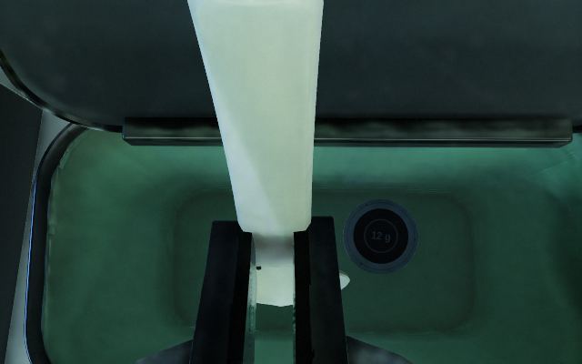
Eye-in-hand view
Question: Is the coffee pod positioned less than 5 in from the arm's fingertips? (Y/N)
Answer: N

